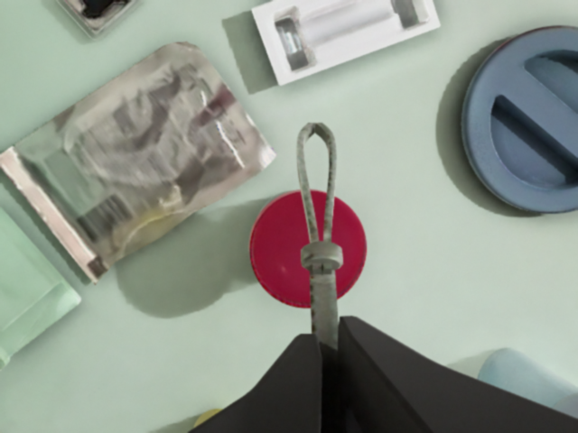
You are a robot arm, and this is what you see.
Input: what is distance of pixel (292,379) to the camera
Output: 7.2 cm.
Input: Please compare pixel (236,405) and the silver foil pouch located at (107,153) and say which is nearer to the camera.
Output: Pixel (236,405).
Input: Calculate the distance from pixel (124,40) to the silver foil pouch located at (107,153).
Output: 5.4 cm.
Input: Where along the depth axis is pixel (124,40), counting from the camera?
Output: 30.3 cm.
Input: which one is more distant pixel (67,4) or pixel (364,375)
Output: Pixel (67,4).
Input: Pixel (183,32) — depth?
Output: 30.5 cm.
